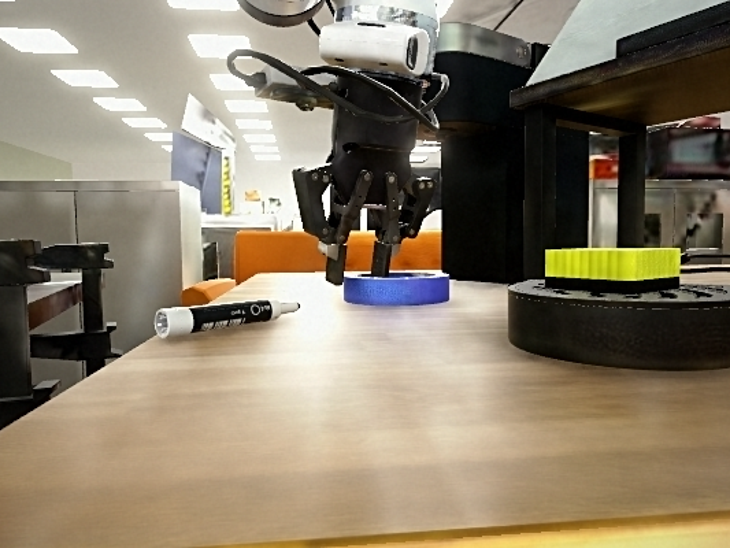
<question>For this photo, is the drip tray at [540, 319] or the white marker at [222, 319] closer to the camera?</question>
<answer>The drip tray.</answer>
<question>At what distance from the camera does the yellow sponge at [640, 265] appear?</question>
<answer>251 mm.</answer>
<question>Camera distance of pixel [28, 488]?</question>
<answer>128 mm.</answer>
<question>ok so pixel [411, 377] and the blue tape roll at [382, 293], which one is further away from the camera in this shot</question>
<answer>The blue tape roll at [382, 293].</answer>
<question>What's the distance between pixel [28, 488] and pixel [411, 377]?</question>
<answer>142 mm.</answer>
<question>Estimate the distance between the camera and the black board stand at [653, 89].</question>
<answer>432 mm.</answer>
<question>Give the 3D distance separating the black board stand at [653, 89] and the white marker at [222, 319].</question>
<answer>392 mm.</answer>
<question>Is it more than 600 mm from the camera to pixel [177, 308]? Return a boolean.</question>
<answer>False</answer>
